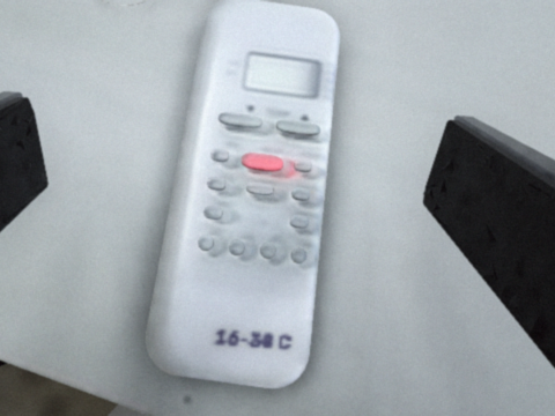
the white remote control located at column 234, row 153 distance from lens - 13.2 centimetres
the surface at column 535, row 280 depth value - 6.3 centimetres
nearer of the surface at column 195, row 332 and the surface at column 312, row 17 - The surface at column 195, row 332
